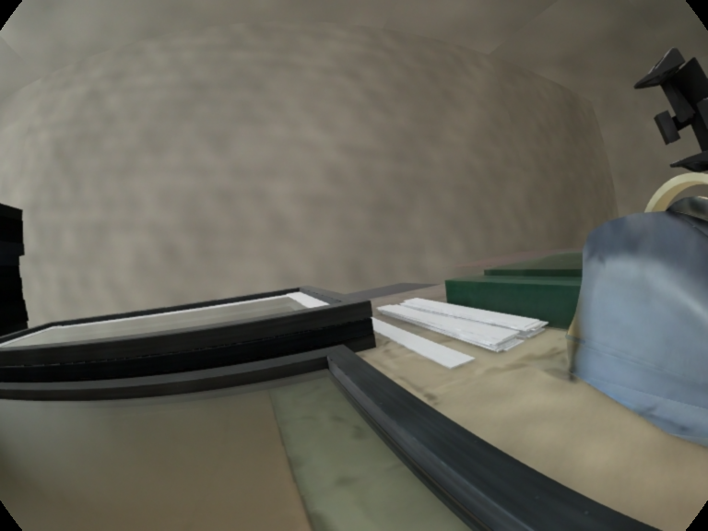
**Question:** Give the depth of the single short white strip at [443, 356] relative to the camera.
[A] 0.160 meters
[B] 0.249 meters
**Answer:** [B]

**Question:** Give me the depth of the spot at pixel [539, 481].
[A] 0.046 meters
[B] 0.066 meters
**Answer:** [B]

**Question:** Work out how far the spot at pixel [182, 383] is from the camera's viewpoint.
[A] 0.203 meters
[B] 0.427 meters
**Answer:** [A]

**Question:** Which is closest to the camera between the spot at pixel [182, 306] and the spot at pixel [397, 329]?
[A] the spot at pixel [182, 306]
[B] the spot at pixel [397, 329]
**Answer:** [B]

